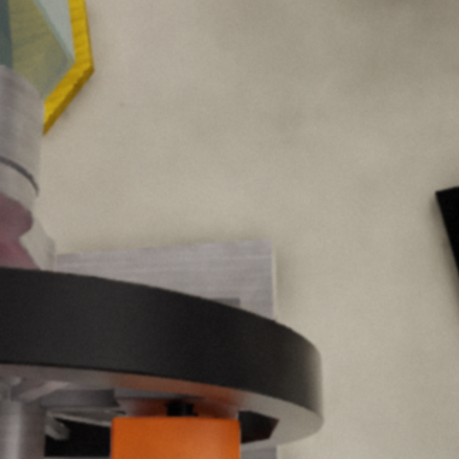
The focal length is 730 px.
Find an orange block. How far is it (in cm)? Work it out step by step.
Location: (216, 445)
Edge pixels: (110, 439), (240, 439)
Size in the image = 240 - 110 = 130 px
Actual size ≈ 2.2 cm
Distance from the camera = focal length · actual size / size in the image = 730 · 2.2 / 130 = 12.4 cm
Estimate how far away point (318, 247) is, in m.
0.241
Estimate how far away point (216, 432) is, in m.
0.125
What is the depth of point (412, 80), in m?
0.252
